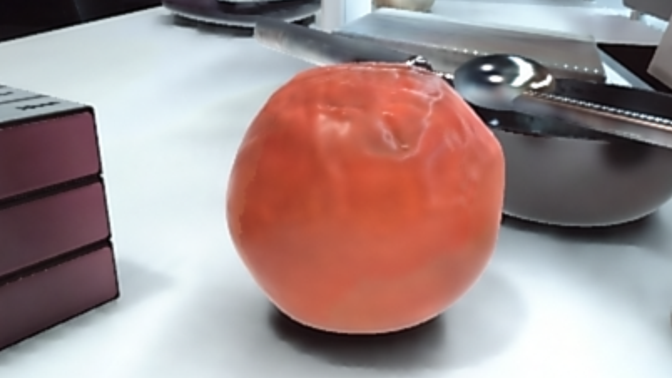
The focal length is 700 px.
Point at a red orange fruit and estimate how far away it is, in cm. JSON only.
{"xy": [336, 241], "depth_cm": 15.7}
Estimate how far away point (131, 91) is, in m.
0.47
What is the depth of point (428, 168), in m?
0.15
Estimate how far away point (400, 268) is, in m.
0.16
